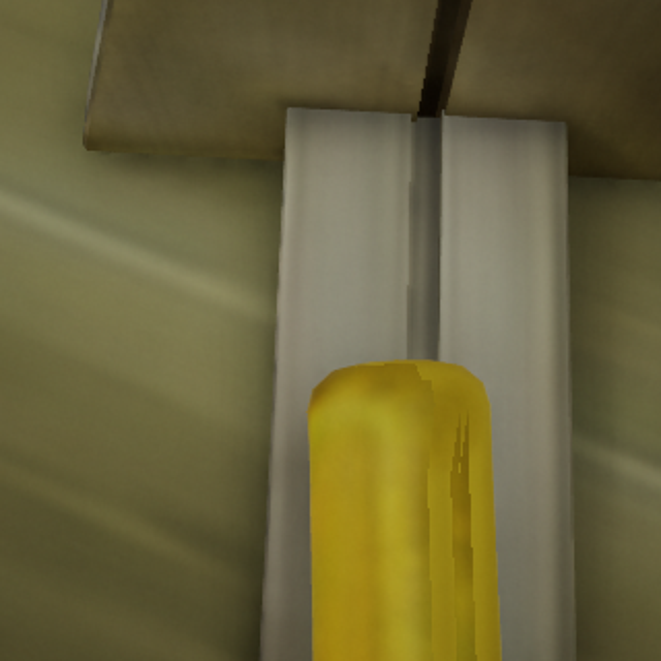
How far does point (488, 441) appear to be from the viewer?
94 mm

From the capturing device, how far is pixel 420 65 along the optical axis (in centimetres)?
14.5

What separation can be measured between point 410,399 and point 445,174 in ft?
0.26

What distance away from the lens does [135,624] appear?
169 millimetres

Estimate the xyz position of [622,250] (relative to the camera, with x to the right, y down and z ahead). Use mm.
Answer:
(57, -16, 183)

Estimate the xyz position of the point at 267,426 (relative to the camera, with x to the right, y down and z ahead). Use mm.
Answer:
(-12, 18, 176)

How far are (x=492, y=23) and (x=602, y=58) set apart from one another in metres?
0.02

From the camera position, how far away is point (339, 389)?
0.09 meters

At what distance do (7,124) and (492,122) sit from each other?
9.7 centimetres

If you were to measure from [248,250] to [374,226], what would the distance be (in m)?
0.03

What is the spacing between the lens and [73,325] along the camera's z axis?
180 millimetres

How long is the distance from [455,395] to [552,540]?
0.215ft

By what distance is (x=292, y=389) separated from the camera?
153mm

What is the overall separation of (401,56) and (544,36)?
0.02 metres

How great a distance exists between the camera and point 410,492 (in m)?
0.09

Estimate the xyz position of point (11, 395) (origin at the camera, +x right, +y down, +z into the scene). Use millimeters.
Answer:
(-60, 12, 178)

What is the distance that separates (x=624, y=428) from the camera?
0.576 ft

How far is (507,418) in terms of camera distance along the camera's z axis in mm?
151
